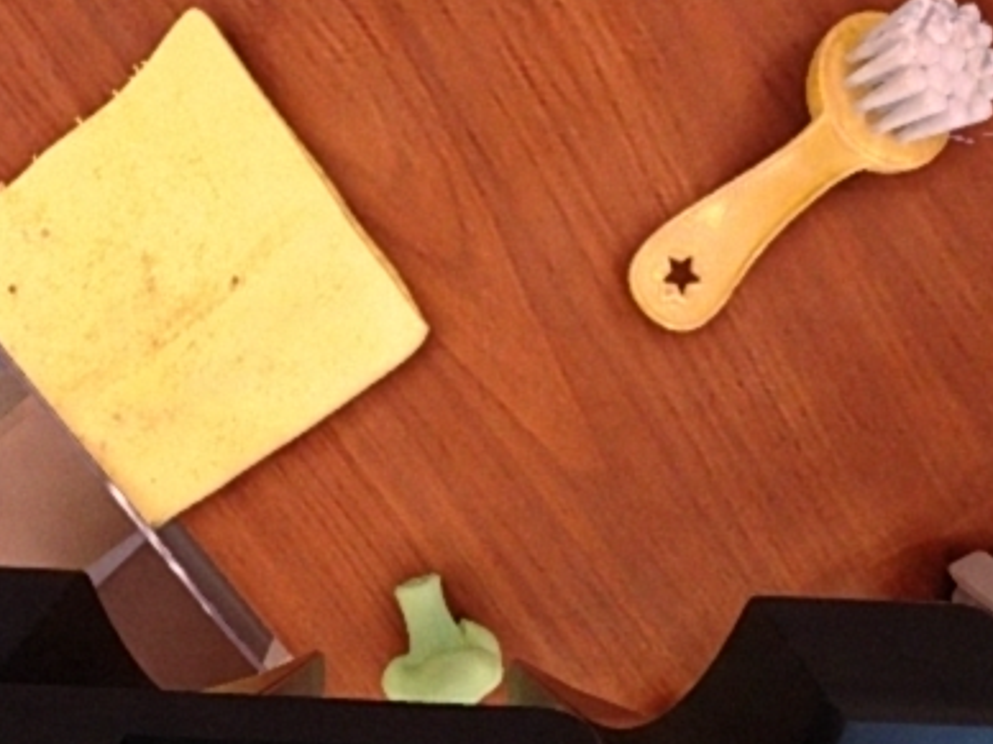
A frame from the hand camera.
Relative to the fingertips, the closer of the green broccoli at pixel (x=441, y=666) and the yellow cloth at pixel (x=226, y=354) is the green broccoli.
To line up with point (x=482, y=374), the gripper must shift right.
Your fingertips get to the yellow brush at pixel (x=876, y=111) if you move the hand 11.1 cm to the right, 12.5 cm up and 6.2 cm forward.
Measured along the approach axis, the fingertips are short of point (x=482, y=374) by 5.9 cm.
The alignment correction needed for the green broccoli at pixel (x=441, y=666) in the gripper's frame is 0.7 cm to the right and 1.4 cm down.
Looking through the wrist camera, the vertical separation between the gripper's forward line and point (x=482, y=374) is 5.3 cm up.
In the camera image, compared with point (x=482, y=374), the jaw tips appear lower.
